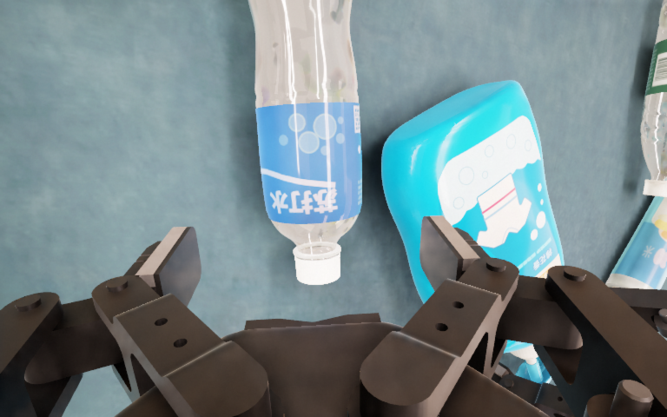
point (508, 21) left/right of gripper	right
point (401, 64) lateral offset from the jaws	right by 3 inches
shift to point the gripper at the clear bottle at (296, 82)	left by 0 inches, up by 2 inches
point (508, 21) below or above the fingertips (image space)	above
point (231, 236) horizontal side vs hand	left
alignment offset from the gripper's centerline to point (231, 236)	left by 2 inches, down by 2 inches
